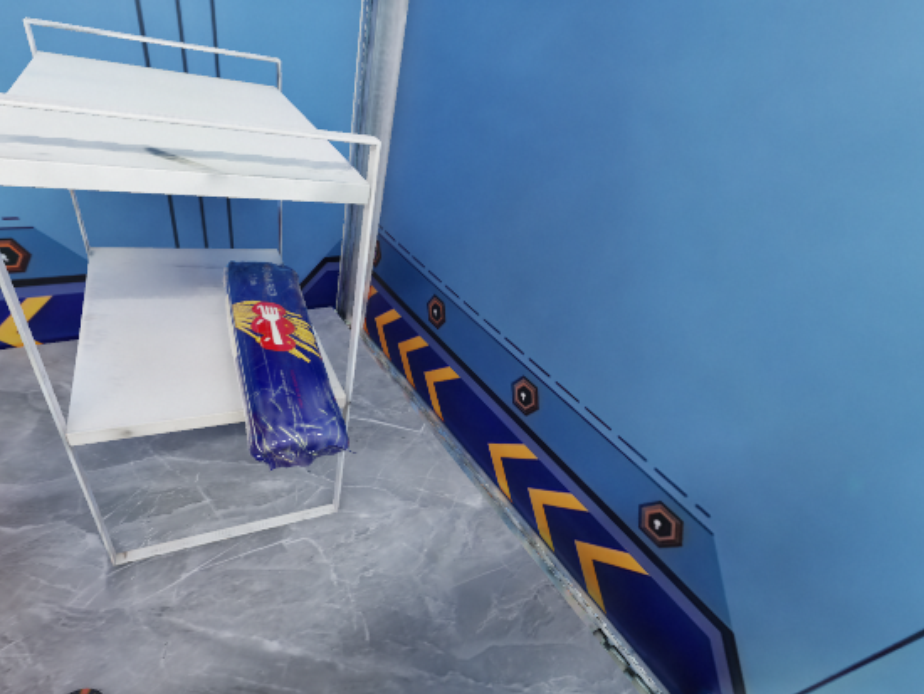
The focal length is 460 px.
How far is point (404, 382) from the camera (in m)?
0.768
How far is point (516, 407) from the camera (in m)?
0.565
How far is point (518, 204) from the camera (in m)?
0.488
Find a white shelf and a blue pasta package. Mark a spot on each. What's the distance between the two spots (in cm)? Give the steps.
White shelf: at (148, 370), depth ~ 37.5 cm
Blue pasta package: at (294, 362), depth ~ 35.4 cm
Difference in the image plane ~ 12.4 cm
Depth difference = 37.5 - 35.4 = 2.1 cm
Straight-line distance = sqrt(difference in the image plane**2 + depth difference**2) = sqrt(12.4**2 + 2.1**2) = 12.6 cm
